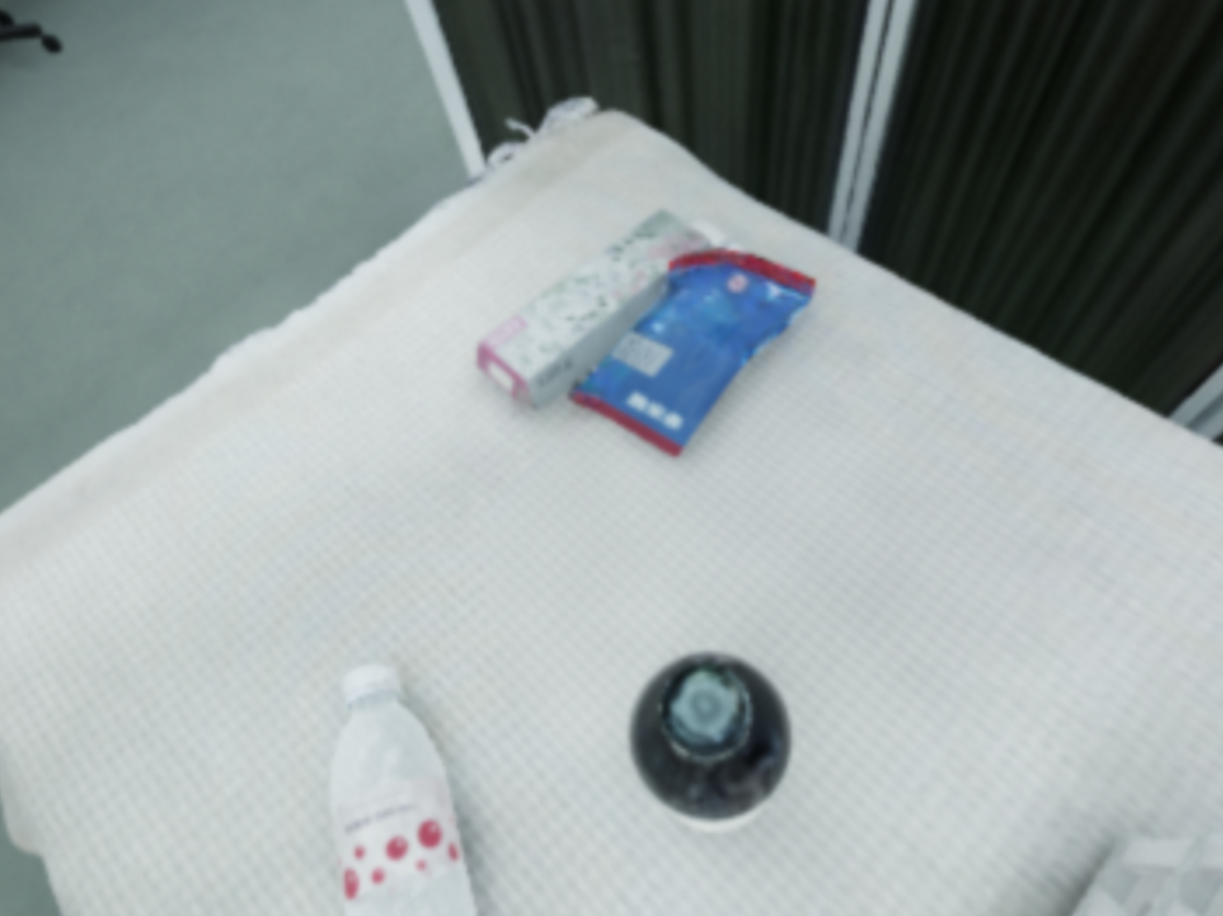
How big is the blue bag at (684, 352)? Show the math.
Physical size ≈ 17.5 cm
Opposite edges: (627, 428), (758, 257)
Apparent size = √((758 − 627)² + (428 − 257)²) = 215 px
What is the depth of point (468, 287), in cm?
58.0
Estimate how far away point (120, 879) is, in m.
0.39
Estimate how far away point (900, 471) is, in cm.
45.4
